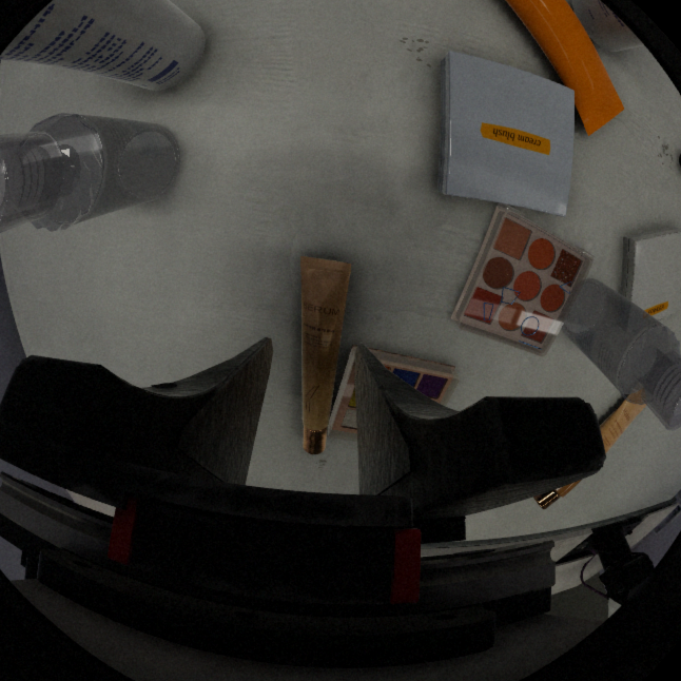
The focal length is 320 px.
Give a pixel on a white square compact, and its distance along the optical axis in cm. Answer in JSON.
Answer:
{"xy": [521, 152], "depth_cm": 11.8}

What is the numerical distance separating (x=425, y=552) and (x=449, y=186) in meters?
0.383

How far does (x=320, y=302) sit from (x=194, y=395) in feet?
0.348

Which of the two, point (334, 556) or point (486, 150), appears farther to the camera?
point (486, 150)

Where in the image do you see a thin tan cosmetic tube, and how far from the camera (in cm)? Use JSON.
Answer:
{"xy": [320, 356], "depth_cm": 17.6}

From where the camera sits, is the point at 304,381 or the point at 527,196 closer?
the point at 527,196

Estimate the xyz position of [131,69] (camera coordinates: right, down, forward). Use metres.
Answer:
(-0.081, -0.111, 0.076)

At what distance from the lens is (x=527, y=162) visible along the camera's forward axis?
121mm

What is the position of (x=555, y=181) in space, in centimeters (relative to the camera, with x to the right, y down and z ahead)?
(10.9, -7.9, 12.4)

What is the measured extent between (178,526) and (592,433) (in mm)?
49

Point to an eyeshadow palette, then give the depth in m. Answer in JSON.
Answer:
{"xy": [527, 259], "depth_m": 0.148}

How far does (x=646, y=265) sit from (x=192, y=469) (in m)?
0.267

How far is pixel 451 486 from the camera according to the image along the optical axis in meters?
0.041

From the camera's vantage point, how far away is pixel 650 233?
0.140 metres

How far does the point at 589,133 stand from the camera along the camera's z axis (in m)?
0.114

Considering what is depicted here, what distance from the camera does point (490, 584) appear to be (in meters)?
0.027

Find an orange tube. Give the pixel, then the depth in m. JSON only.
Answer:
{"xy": [588, 110], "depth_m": 0.106}

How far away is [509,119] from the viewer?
0.111 meters

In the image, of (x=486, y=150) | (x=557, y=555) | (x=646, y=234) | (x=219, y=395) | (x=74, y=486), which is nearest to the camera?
(x=74, y=486)

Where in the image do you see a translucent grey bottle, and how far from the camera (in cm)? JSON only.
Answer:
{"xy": [617, 325], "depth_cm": 12.6}

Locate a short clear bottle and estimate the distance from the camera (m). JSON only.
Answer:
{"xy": [95, 188], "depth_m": 0.079}

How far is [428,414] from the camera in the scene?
0.066 m

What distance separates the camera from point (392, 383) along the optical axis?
0.096 meters
